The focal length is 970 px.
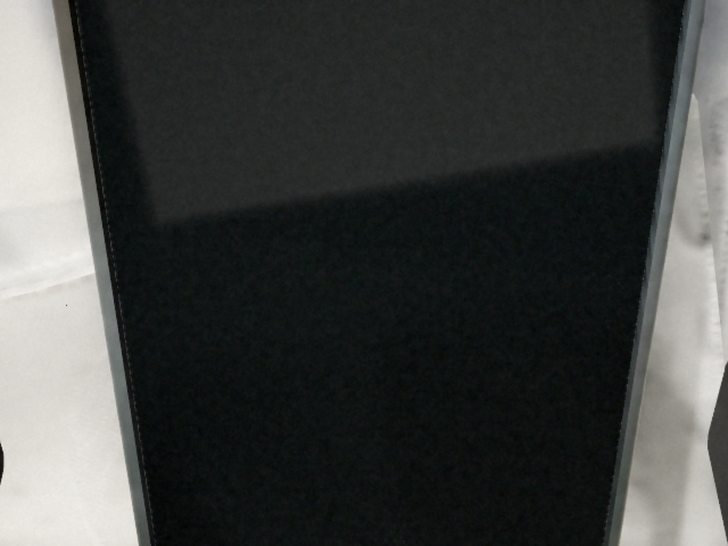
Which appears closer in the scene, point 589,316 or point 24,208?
point 589,316

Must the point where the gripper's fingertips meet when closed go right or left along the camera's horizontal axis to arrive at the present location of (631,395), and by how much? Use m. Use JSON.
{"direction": "right", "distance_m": 0.041}

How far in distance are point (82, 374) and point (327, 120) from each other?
8.5cm

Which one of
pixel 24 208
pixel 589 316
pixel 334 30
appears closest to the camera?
pixel 334 30

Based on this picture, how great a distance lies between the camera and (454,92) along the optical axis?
0.396 feet

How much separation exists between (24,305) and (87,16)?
0.228 feet

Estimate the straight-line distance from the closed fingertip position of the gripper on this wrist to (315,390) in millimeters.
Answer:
23

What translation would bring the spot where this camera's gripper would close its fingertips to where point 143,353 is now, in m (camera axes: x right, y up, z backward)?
(-0.030, 0.005, -0.019)

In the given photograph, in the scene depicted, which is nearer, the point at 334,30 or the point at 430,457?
the point at 334,30

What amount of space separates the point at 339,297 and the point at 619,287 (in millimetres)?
39

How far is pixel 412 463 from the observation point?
0.149 meters

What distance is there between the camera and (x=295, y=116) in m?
0.122

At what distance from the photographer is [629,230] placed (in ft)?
0.428

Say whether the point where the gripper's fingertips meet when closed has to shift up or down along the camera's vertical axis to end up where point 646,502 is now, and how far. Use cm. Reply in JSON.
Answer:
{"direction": "down", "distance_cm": 3.4}

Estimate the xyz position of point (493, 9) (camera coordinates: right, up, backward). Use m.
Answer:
(0.015, 0.031, -0.116)

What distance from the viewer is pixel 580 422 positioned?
14.6cm

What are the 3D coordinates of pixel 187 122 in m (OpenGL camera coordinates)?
(-0.022, 0.019, -0.122)

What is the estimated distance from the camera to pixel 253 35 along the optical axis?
0.382 ft

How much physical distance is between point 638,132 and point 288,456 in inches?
2.73

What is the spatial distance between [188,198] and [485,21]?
0.044 meters

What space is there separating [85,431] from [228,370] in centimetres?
6.5

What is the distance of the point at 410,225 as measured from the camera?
0.129 metres

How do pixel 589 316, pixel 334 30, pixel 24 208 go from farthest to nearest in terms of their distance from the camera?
pixel 24 208
pixel 589 316
pixel 334 30

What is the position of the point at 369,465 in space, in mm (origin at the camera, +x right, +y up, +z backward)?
(1, -29, -149)

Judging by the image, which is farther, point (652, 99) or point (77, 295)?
point (77, 295)

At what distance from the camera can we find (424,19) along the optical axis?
11.6cm

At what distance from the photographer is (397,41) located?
117 millimetres
